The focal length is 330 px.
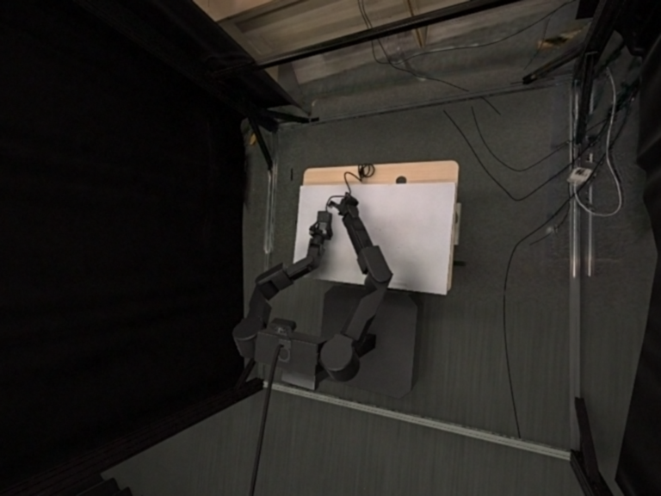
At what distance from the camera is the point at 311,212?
175.4 centimetres

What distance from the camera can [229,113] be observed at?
105.42 inches

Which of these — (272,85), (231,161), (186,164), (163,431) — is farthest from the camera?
(231,161)

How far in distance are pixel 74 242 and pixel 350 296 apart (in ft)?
4.810

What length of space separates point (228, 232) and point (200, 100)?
3.193ft

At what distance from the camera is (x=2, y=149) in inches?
50.10

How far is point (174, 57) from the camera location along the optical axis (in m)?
1.770

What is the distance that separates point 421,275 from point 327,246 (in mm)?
494

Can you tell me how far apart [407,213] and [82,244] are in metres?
1.540

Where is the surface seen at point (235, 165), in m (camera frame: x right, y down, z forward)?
(-0.770, -0.666, 2.651)

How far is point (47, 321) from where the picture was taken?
4.701ft

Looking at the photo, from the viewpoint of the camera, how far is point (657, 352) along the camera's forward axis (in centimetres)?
146.1

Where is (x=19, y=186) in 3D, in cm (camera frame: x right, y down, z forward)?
(-125.8, -24.9, 132.4)

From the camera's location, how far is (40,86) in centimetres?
140.7

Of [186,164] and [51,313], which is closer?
[51,313]

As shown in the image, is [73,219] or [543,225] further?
[543,225]

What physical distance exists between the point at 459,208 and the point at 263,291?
129.5 centimetres

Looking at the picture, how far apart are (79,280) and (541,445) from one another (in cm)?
252.2

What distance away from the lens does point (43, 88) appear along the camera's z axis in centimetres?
141.6

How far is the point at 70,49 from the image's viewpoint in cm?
154.0

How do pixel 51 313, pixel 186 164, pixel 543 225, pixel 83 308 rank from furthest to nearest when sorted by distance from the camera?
pixel 186 164 → pixel 543 225 → pixel 83 308 → pixel 51 313

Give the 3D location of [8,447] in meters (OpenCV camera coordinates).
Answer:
(-1.268, 0.784, 1.288)
